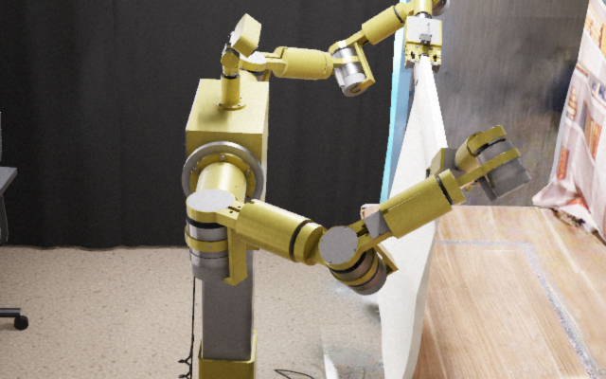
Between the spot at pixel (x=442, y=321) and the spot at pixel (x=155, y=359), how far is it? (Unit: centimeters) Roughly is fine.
154

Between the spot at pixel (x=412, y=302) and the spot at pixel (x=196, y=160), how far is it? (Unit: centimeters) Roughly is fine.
55

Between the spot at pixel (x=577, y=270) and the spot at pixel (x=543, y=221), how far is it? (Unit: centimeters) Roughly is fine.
28

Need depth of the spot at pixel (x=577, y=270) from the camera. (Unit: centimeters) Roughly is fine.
278

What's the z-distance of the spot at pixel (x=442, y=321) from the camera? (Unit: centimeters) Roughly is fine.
253

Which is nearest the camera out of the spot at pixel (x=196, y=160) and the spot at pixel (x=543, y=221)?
spot at pixel (x=196, y=160)

